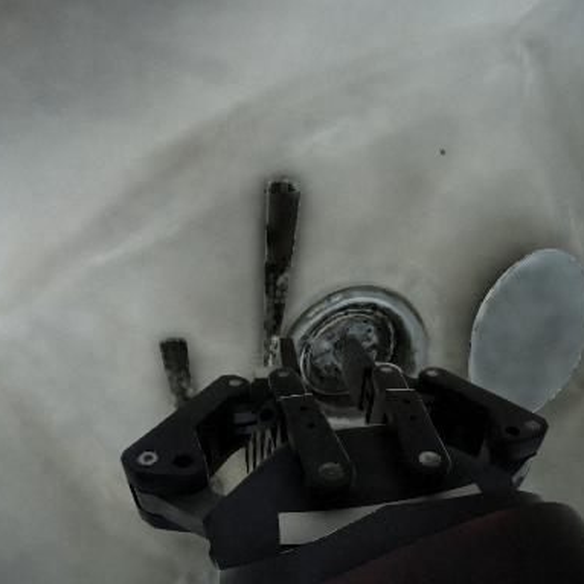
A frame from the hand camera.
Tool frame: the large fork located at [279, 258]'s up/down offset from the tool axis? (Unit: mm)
Up: 45 millimetres
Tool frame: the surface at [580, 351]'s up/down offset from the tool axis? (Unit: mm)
Down: 17 millimetres
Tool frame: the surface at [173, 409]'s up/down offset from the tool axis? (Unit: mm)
Down: 67 millimetres
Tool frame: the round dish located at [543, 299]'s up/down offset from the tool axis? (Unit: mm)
Up: 20 millimetres
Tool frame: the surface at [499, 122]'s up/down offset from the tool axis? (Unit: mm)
Up: 154 millimetres
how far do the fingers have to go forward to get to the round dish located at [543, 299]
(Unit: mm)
38 millimetres
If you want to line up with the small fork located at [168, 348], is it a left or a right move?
Left
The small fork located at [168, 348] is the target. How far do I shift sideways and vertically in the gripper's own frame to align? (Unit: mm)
Left: 92 millimetres and down: 16 millimetres
